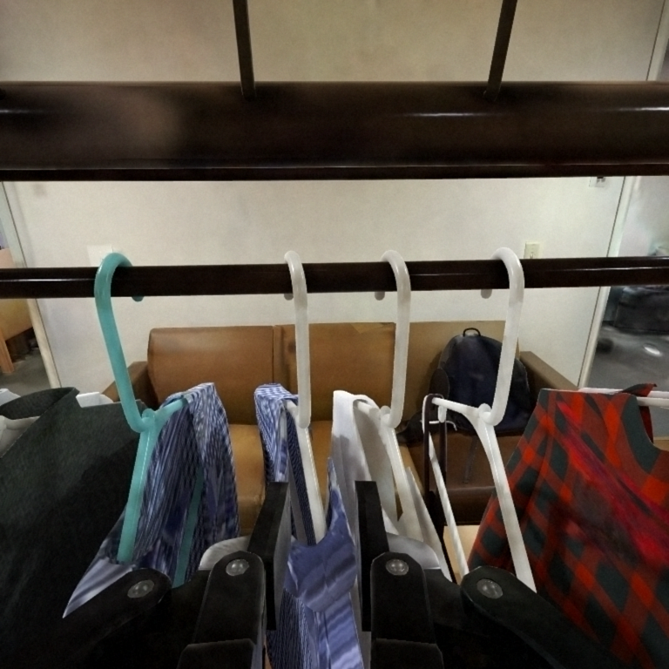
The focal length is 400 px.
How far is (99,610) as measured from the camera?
3.10 inches

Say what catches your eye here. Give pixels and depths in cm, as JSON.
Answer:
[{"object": "clothes rack", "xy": [542, 113], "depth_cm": 9.0}, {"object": "teal plastic hanger", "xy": [152, 421], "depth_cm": 24.2}]

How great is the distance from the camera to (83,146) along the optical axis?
8.9 cm

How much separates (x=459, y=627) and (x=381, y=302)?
6.435ft

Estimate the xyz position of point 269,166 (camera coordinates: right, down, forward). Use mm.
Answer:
(-16, -41, 98)

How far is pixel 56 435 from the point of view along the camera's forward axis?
0.27 meters

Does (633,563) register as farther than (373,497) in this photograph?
Yes

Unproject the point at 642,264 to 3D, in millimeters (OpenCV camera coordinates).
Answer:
(167, -38, 216)

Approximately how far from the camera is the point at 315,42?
1620 millimetres

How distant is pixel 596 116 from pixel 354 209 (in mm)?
1843

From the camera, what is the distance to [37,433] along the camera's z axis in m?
0.24

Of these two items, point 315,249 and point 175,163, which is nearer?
point 175,163

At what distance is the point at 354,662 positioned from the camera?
0.549 feet

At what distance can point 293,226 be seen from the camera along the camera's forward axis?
187.3 cm

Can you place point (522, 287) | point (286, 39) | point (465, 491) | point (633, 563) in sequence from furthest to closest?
point (286, 39), point (465, 491), point (633, 563), point (522, 287)

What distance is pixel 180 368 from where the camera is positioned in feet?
6.07

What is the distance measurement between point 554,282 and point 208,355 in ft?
5.88

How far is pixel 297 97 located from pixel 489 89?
0.04 metres
